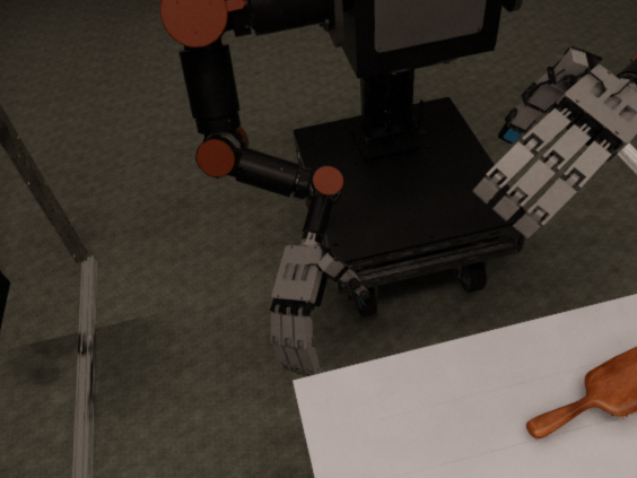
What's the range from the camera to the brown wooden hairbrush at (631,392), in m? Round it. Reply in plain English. The depth is 0.9 metres.
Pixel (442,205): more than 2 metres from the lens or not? nope
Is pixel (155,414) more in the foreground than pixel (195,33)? nope
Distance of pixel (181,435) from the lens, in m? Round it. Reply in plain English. About 1.6 metres from the camera.
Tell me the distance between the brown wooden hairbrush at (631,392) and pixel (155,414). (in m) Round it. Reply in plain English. Just about 1.2 metres.
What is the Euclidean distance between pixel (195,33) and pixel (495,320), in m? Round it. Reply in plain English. Best guess: 1.2 metres.
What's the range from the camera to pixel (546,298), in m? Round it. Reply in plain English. 1.8 metres.
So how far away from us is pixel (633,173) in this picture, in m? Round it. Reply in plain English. Approximately 2.1 metres.
